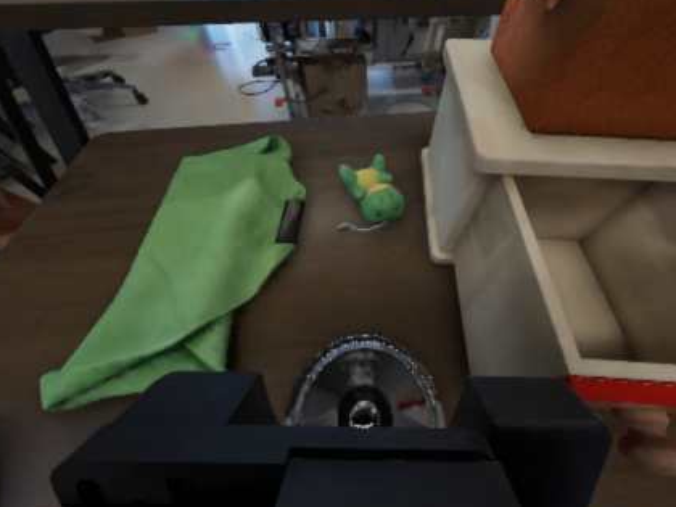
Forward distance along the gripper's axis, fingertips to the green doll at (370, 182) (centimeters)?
12.7 cm
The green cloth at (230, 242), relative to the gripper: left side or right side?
Left
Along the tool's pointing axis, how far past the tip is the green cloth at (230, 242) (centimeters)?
7.8 cm
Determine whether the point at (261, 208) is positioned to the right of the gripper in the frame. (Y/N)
N
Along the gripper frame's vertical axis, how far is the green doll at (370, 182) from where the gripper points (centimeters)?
12.8 cm up
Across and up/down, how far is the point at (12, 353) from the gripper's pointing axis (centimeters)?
24.6 cm left and 1.4 cm up
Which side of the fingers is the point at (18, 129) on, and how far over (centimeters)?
33.9 cm left
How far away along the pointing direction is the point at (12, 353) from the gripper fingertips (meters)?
0.034 m
